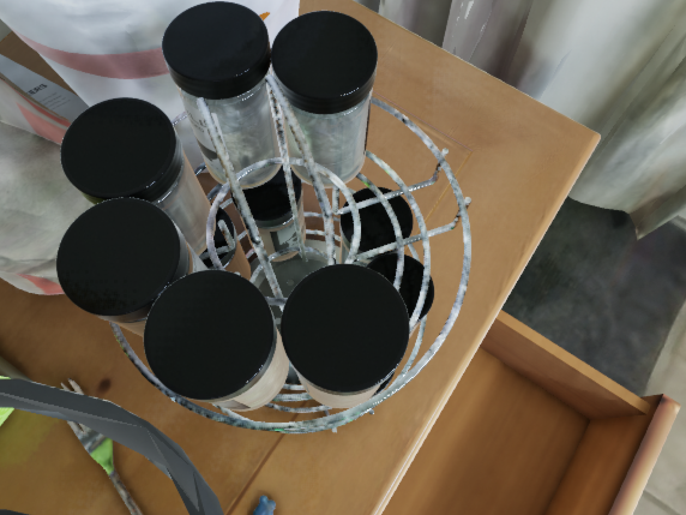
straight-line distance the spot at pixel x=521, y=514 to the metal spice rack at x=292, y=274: 39.9 cm
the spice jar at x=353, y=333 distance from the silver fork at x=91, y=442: 29.4 cm
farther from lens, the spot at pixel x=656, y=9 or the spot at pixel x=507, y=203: The spot at pixel x=656, y=9
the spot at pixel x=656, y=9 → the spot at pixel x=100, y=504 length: 98.0 cm
